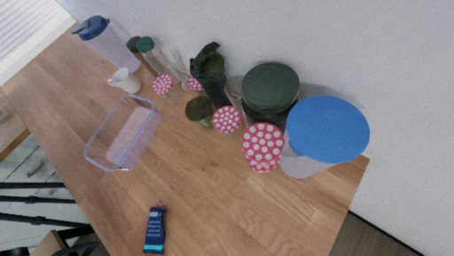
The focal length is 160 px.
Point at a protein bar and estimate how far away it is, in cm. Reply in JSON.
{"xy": [156, 214], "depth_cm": 46.6}
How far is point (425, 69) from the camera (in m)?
0.201
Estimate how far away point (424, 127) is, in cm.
26.6
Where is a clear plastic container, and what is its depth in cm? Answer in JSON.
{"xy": [133, 118], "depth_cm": 66.0}
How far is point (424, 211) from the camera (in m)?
0.490
